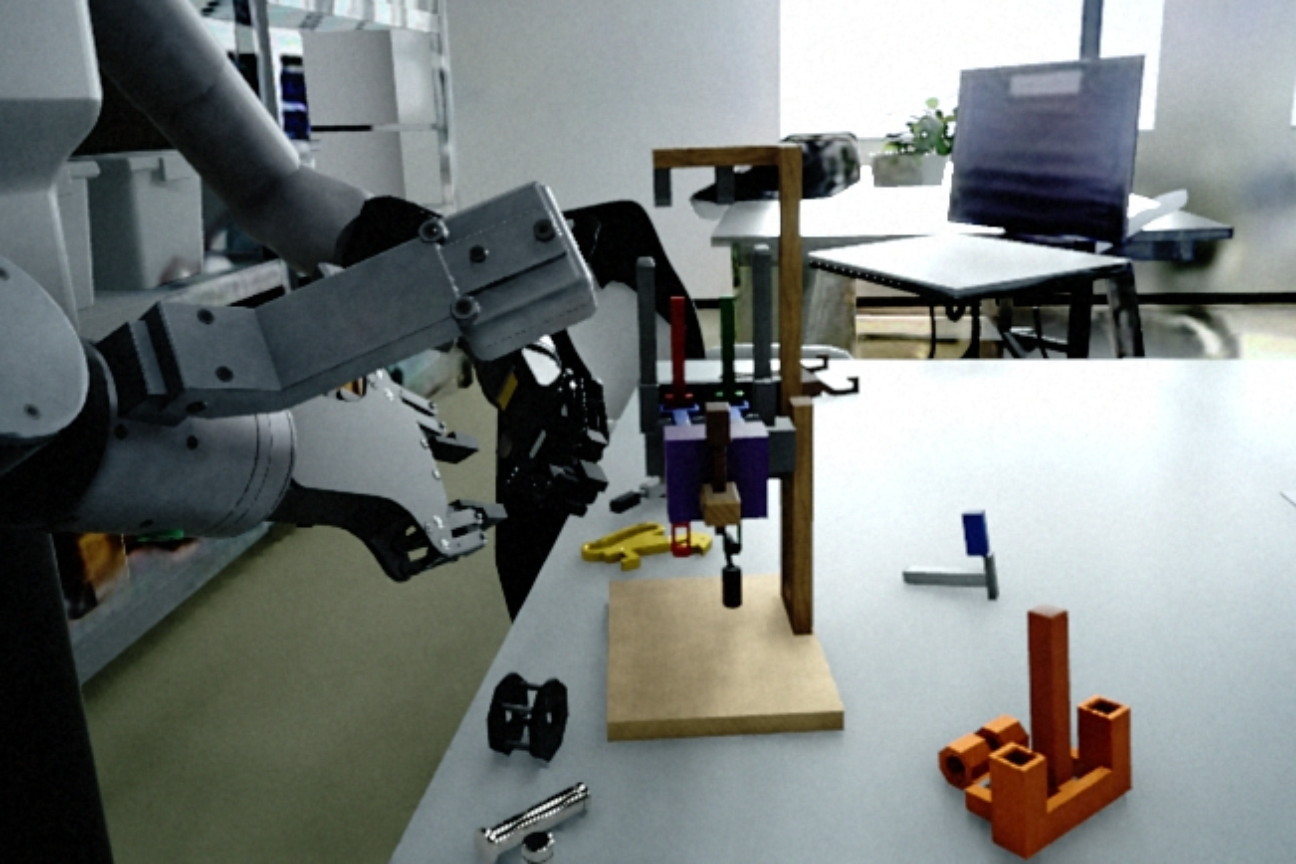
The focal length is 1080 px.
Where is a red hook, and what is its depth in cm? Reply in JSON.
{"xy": [677, 323], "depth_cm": 61.6}
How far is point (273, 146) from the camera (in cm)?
96.6
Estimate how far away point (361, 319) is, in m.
0.324
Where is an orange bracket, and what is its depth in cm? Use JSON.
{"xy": [1036, 817], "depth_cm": 46.3}
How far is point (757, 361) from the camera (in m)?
0.601
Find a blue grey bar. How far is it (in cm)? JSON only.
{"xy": [976, 578], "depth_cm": 70.3}
